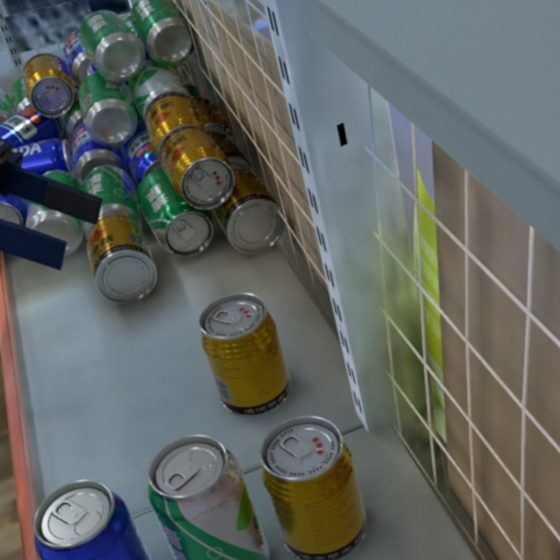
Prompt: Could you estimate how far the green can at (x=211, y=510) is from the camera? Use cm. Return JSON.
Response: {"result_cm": 60.2}

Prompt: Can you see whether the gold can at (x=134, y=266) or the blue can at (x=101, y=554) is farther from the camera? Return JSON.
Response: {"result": "gold can"}

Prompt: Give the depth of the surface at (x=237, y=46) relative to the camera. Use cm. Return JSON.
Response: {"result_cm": 93.8}

